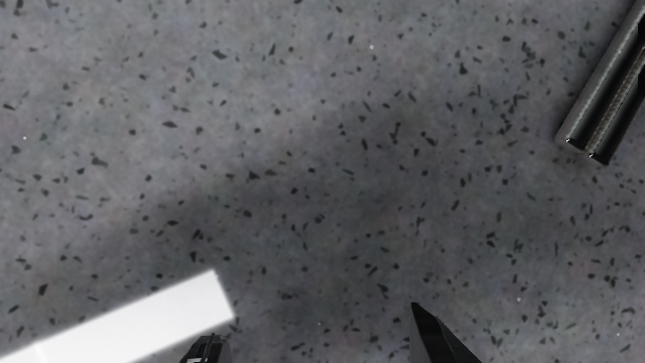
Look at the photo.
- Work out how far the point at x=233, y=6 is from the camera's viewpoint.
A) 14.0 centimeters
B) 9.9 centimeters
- A)
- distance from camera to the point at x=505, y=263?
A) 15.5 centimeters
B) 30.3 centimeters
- A)
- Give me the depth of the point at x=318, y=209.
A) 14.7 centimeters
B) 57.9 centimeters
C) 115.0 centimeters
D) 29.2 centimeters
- A)
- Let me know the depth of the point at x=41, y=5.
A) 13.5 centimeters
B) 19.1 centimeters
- A)
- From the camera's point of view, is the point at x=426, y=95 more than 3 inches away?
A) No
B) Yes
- B)
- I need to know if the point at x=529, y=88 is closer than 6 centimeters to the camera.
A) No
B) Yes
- A)
